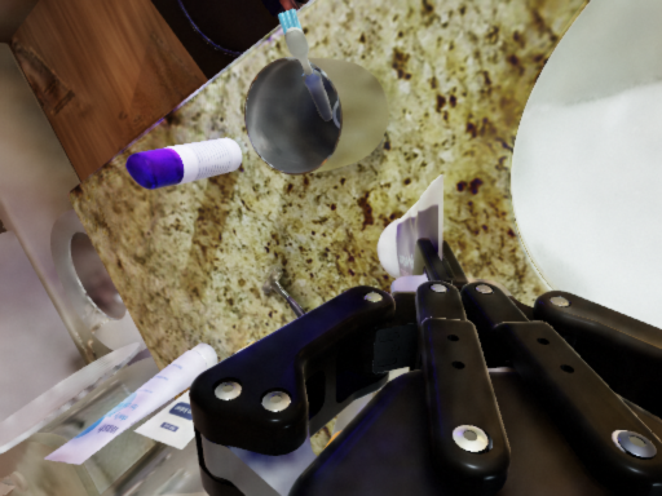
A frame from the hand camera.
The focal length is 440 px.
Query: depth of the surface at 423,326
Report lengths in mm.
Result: Roughly 100 mm from the viewpoint.
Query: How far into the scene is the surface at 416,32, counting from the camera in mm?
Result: It's roughly 358 mm from the lens.
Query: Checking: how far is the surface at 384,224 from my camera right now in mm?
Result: It's roughly 419 mm from the lens.
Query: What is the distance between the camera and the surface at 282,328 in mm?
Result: I'd estimate 103 mm.
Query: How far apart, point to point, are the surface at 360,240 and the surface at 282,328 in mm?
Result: Best guess: 336 mm.
